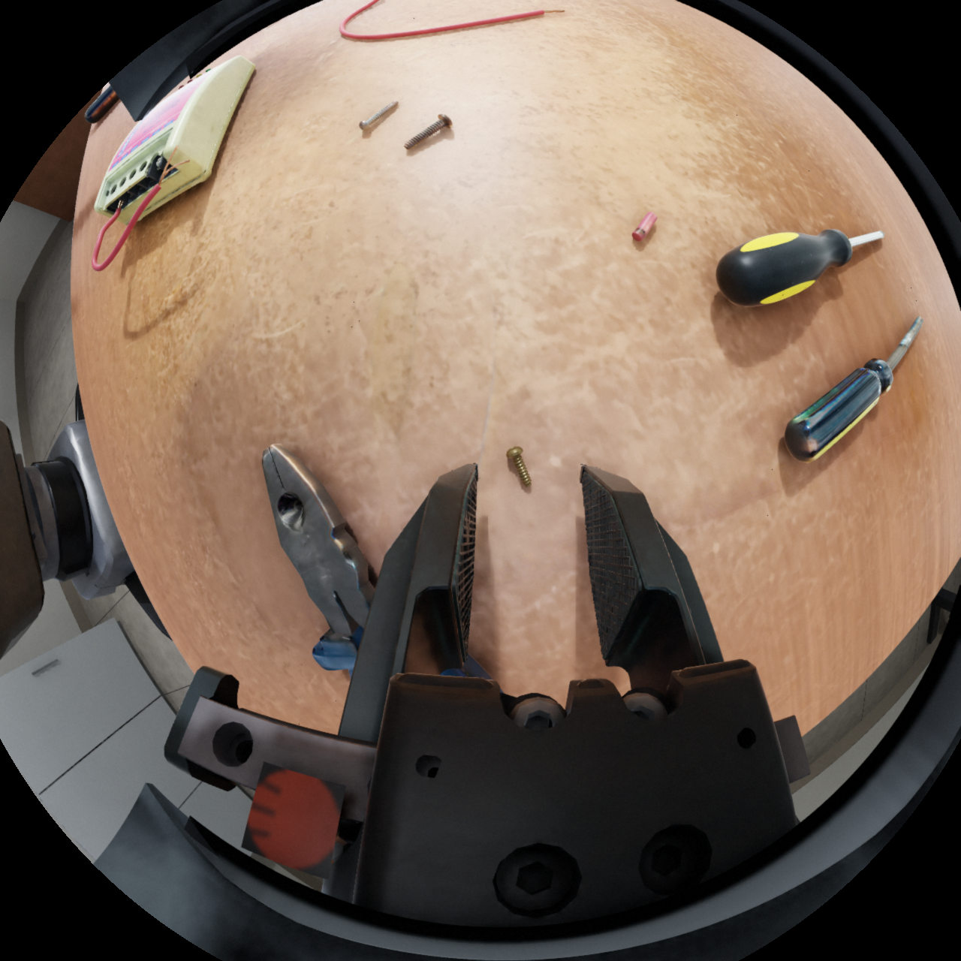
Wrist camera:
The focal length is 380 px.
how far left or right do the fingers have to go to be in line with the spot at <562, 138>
About 1.6 centimetres right, I think.
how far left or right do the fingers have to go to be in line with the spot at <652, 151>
About 5.5 centimetres right, I think.
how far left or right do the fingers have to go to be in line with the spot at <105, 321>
About 23.6 centimetres left, I think.
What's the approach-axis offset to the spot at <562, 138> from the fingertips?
Around 8.0 centimetres to go.
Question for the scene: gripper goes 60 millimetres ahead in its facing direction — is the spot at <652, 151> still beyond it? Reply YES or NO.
YES
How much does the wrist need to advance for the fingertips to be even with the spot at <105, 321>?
Estimated 5.7 centimetres.
